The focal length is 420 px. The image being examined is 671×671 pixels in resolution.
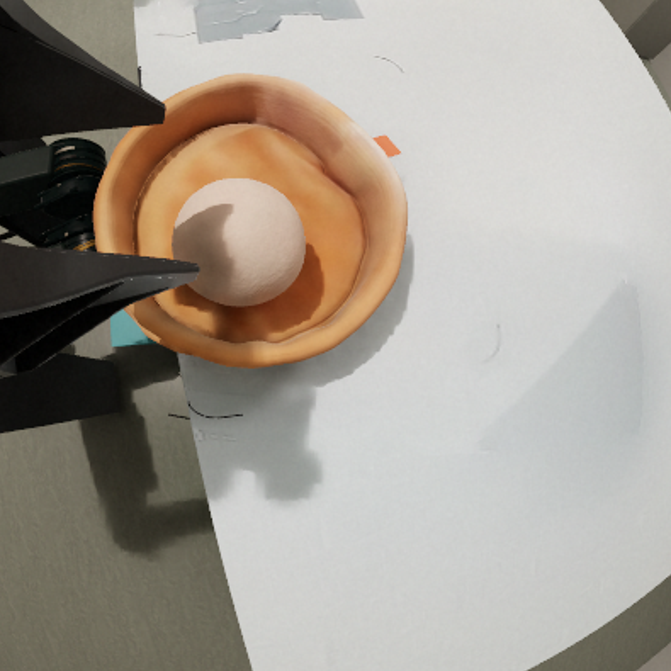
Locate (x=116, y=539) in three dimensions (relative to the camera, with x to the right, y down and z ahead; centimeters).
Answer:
(-58.7, 58.0, 95.5)

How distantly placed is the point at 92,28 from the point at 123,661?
227.3cm

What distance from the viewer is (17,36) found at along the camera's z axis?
0.080 m

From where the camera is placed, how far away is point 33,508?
913 millimetres

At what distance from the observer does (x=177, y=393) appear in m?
1.037

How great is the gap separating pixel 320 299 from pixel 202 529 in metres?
0.947

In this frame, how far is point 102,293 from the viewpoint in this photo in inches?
4.55

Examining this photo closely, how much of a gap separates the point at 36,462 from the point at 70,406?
46.0 cm

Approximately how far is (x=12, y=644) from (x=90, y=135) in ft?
5.787

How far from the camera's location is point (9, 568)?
2.841 ft

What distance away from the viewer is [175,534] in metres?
0.990

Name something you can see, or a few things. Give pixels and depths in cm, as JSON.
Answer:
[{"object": "pale pinkish sphere", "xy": [243, 226], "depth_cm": 22.4}]

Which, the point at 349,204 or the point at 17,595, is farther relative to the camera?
the point at 17,595

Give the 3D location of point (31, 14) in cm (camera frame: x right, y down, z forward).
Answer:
(-9.4, -10.9, 8.2)

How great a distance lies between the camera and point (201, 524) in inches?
39.66

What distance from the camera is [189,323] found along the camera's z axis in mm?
294

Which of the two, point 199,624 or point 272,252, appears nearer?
point 272,252
